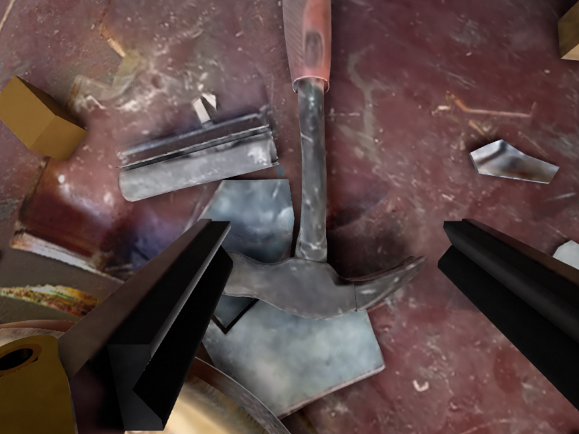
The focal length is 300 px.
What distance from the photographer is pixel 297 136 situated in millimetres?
219

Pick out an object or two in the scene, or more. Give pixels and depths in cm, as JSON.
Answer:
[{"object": "little mustard-brown block", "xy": [62, 136], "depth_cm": 22.4}, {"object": "grey half-round strip", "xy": [182, 166], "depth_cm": 19.9}]

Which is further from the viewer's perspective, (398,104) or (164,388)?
(398,104)

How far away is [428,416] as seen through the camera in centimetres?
18.8

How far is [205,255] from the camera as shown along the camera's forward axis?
8.7cm

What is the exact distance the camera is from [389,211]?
0.20 metres

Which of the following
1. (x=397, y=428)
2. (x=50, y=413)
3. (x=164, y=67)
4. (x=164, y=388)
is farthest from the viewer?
(x=164, y=67)

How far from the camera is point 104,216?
229 millimetres

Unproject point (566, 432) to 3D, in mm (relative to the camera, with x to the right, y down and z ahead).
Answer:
(166, 129, 178)

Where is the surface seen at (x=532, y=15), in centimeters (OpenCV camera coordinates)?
(18.0, -14.9, 20.9)

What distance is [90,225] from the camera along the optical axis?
229 mm

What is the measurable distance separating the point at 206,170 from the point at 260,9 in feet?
0.48

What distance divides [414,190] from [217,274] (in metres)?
0.15

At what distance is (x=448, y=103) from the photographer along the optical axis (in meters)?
0.21

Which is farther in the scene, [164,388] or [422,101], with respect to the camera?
[422,101]

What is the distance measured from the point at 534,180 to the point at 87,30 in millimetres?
369

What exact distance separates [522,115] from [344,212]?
0.14 metres

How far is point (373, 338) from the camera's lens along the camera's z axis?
0.19 meters
